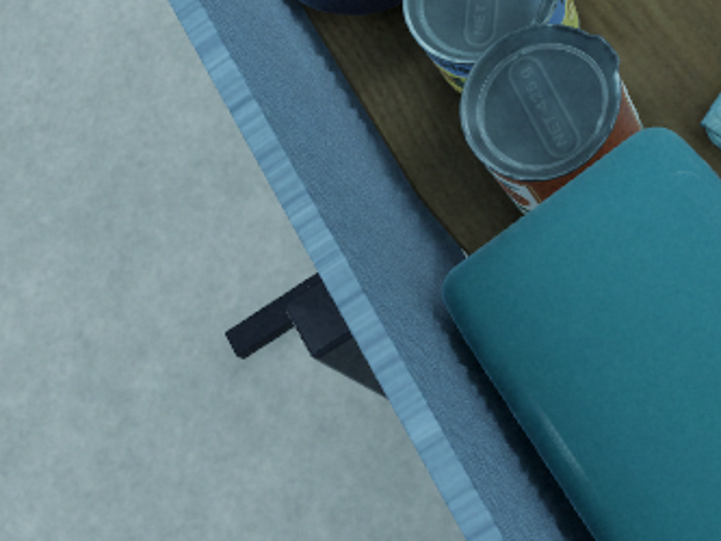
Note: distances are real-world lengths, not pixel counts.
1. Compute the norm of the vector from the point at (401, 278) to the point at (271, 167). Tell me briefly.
About 0.08 metres apart.
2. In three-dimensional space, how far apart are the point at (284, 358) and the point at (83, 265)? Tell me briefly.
approx 0.27 metres
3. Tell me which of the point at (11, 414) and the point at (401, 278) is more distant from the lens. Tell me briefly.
Probably the point at (11, 414).
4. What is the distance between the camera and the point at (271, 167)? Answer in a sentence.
It's roughly 0.39 metres from the lens.
